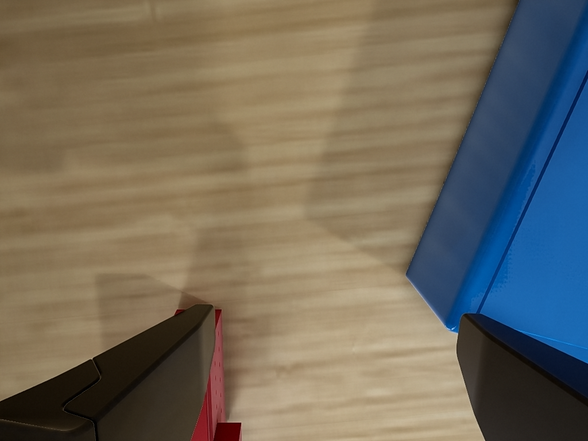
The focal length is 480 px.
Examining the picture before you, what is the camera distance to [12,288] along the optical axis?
0.169m

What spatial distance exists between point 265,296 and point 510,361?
0.328 ft

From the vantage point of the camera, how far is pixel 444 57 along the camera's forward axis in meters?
0.152

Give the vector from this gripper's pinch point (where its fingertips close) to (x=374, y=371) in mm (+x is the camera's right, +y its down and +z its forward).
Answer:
(20, 31, 71)

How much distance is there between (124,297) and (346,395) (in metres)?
0.089

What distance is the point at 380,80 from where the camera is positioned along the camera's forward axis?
15.4 cm

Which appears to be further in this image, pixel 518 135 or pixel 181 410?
pixel 518 135

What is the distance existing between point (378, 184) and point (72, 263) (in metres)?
0.109

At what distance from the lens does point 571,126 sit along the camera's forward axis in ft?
0.373

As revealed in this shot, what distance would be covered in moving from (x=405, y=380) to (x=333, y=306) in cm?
4.1

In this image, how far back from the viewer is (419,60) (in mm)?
153

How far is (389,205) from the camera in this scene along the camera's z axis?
0.538 ft

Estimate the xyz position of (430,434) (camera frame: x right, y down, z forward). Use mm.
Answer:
(53, 83, 187)

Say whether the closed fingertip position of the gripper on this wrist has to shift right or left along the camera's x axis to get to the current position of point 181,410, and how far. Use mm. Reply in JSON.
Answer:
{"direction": "left", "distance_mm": 29}

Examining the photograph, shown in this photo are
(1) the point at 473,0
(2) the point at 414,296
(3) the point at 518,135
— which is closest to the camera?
(3) the point at 518,135

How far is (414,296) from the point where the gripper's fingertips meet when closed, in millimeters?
72

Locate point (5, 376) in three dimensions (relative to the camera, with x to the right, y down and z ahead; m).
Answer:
(-0.106, 0.057, 0.178)

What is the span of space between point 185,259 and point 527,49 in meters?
0.123

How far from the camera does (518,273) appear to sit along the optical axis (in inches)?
4.83

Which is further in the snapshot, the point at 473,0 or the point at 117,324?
the point at 117,324

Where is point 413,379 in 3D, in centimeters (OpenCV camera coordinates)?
(4.5, 5.9, 18.1)

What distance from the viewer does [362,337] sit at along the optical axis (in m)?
0.176

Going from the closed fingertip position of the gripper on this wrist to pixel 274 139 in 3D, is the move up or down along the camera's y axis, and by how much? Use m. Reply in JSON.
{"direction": "up", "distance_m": 0.051}

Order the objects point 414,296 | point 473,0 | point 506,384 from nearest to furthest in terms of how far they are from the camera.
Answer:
point 506,384, point 473,0, point 414,296

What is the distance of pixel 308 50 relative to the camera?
151 mm

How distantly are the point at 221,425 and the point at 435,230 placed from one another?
9.5cm

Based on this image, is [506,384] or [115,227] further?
[115,227]
